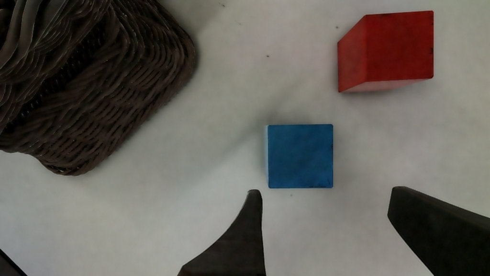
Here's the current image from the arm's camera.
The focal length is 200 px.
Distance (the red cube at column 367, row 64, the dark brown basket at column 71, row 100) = 21.7 centimetres
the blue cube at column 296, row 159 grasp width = 5.5 centimetres
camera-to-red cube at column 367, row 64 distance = 15.1 centimetres
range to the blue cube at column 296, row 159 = 15.5 centimetres
